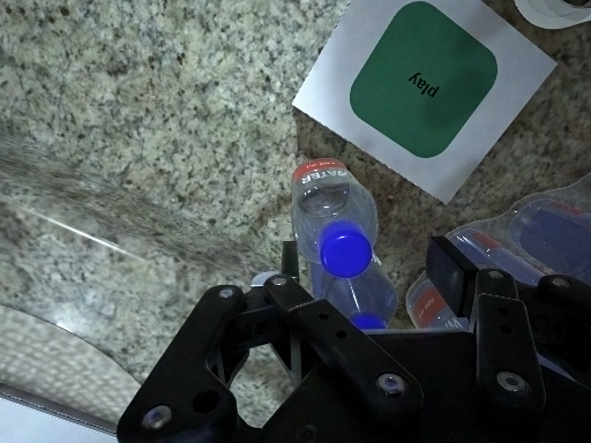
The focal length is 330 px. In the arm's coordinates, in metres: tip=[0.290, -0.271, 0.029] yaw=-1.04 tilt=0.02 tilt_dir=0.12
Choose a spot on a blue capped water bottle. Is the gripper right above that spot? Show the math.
Blue capped water bottle: pixel (319, 203)
Going straight down, the gripper lands at: (353, 238)
Gap right in the image ≈ -0.016 m
Gap up in the image ≈ 0.010 m
Image right, in the arm's axes = (cos(yaw), sin(yaw)) = (cos(-1.04), sin(-1.04)) = (0.506, -0.862)
Image up, in the arm's axes = (-sin(yaw), cos(yaw)) = (0.862, 0.506)
Move = gap right × image right + gap up × image up = -0.016 × (0.506, -0.862) + 0.010 × (0.862, 0.506) = (0.001, 0.019) m
Goal = tip + move = (0.290, -0.271) + (0.001, 0.019) = (0.291, -0.252) m
Distance to move = √(0.001² + 0.019²) = 0.019 m
Lined up (within 0.02 m)? 0.019 < 0.02, so yes
